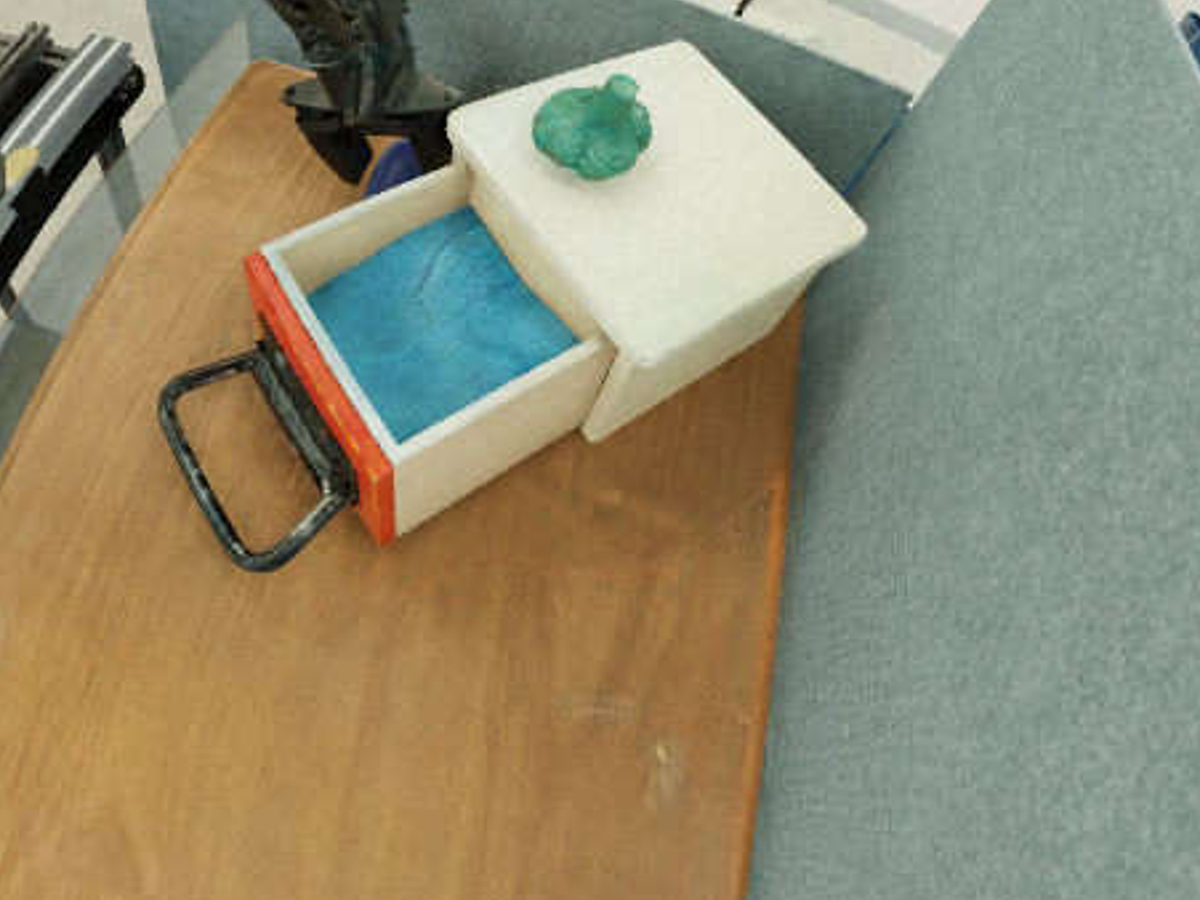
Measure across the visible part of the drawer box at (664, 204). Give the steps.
True size ≈ 17.0 cm
Edge pixels: (597, 63), (736, 353)
Apparent size = sqrt((736 - 597)^2 + (353 - 63)^2) = 322 px
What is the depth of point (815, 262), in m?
0.37
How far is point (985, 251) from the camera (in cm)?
31.7
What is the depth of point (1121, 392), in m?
0.21
